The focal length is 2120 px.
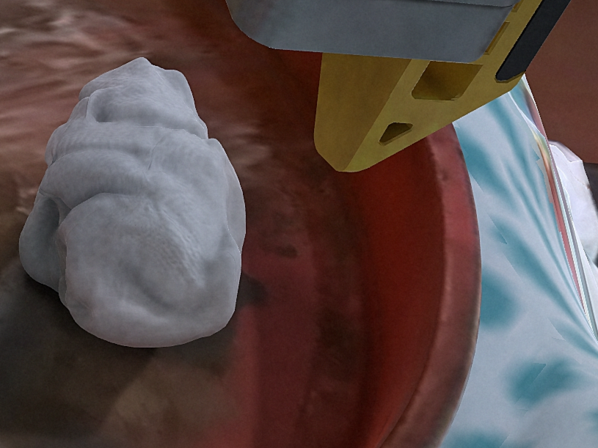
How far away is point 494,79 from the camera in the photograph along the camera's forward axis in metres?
0.396

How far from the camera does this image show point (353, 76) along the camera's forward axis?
0.404 metres

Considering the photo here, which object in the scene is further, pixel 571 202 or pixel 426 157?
pixel 571 202

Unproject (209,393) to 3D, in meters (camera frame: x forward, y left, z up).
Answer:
(0.470, 0.020, -0.038)

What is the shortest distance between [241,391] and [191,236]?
43 millimetres

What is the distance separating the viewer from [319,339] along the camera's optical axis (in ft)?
1.618

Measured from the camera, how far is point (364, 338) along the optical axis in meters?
0.496

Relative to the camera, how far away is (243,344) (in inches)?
19.04

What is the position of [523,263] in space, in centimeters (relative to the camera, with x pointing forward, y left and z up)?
(55.2, -5.9, -1.0)

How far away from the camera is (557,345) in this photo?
0.531m

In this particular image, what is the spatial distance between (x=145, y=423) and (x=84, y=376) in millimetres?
17

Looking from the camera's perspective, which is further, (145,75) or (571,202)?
(571,202)

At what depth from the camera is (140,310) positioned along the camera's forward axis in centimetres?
44.5

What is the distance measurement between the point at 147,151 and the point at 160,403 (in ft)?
0.181

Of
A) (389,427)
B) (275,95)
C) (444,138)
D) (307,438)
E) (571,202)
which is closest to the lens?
(389,427)

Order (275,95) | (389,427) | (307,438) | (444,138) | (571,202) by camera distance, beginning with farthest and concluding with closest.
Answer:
(571,202)
(275,95)
(444,138)
(307,438)
(389,427)

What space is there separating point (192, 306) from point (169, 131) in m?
0.041

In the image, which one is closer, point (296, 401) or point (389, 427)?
point (389, 427)

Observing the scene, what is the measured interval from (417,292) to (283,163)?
68 millimetres

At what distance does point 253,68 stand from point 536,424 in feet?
0.402

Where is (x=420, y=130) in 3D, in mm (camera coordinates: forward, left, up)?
(401, -23, 18)

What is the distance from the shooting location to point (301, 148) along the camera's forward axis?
1.764 ft

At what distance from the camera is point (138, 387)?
1.522 ft
